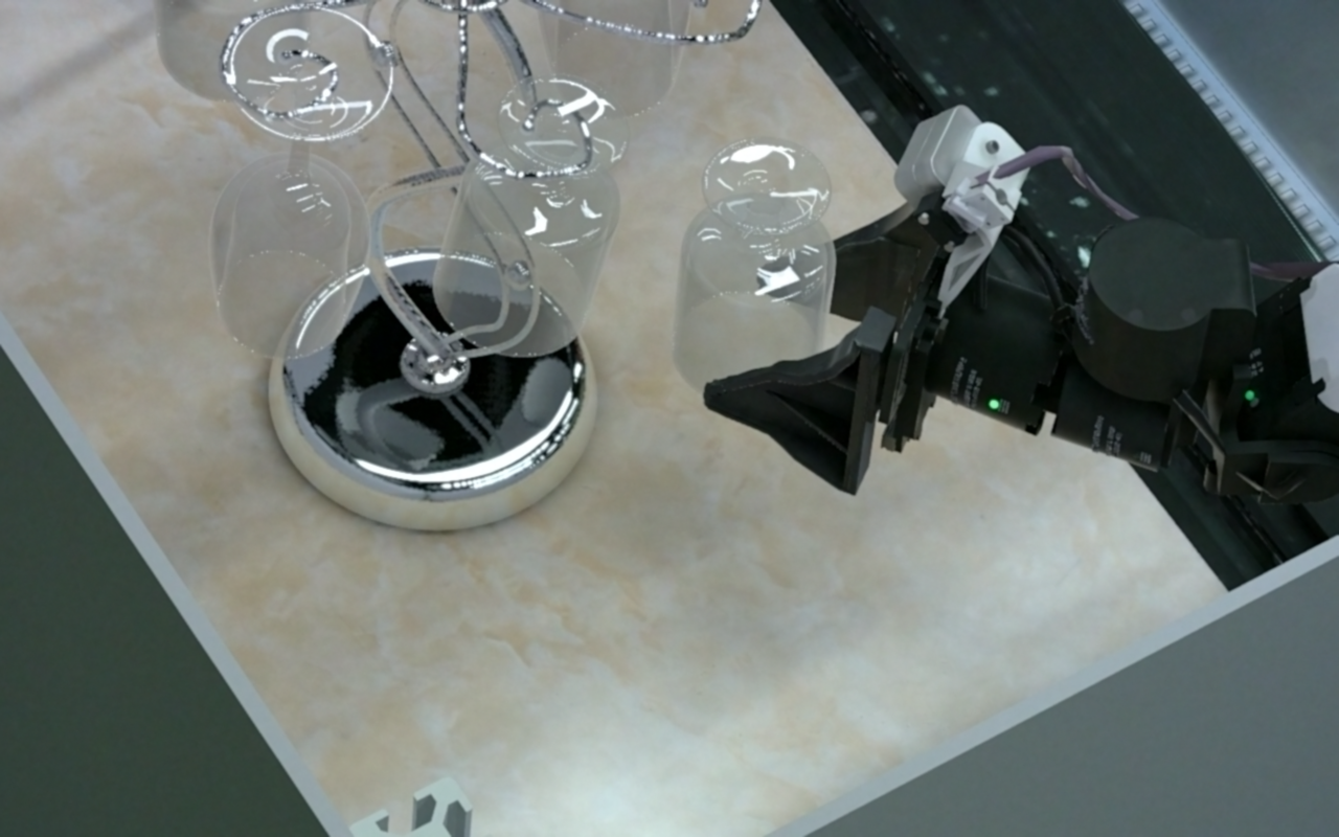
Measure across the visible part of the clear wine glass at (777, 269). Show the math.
True size ≈ 6.8 cm
Endpoints: (679, 260), (833, 275)
Apparent size = √((833 - 679)² + (275 - 260)²) = 155 px
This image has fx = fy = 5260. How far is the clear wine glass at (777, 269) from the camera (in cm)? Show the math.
Depth = focal length × true size / apparent size = 5260 × 6.8 / 155 = 230.8 cm
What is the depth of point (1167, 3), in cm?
264.4
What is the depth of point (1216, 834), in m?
1.464
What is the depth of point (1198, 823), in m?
1.449
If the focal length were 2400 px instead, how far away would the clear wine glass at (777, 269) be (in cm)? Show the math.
Depth = focal length × true size / apparent size = 2400 × 6.8 / 155 = 105.3 cm
